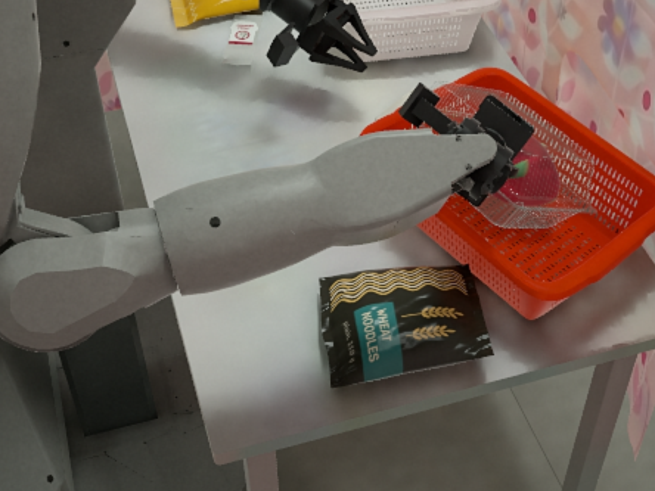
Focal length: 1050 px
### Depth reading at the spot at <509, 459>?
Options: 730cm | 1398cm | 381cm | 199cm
199cm

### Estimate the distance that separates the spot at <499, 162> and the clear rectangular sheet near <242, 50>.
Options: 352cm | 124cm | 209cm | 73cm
73cm

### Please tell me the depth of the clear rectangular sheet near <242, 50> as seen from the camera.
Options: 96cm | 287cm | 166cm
166cm

